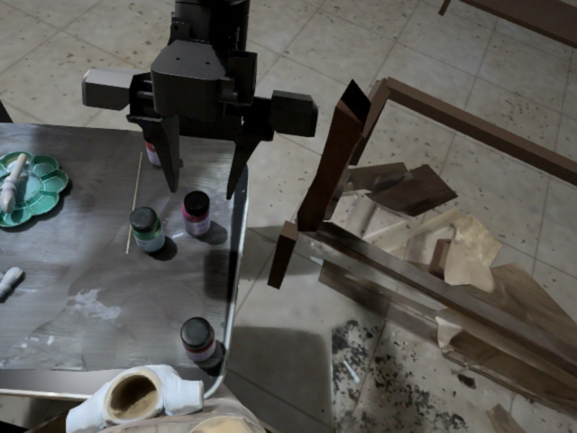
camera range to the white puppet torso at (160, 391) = 33.7 centimetres.
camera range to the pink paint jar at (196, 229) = 53.1 centimetres.
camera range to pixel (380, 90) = 119.5 centimetres.
